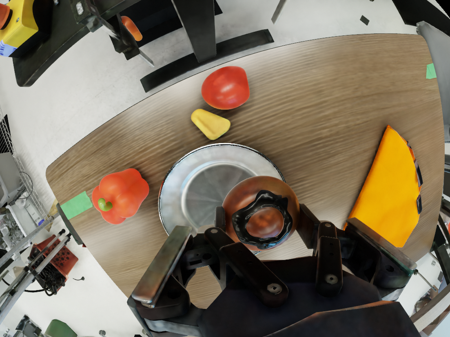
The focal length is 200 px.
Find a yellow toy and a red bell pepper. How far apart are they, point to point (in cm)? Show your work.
Yellow toy: at (205, 117), depth ≈ 18.4 cm
Red bell pepper: at (127, 189), depth ≈ 17.2 cm
Difference across the image ≈ 9.8 cm
Depth difference = 18.4 − 17.2 = 1.2 cm
Total distance = √(difference across the image² + depth difference²) = √(9.8² + 1.2²) = 9.9 cm
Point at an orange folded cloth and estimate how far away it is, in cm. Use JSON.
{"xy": [391, 178], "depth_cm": 19.7}
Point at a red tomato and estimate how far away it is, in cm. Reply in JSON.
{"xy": [218, 89], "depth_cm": 14.9}
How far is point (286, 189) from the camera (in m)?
0.15
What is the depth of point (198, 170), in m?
0.21
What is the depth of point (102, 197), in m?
0.17
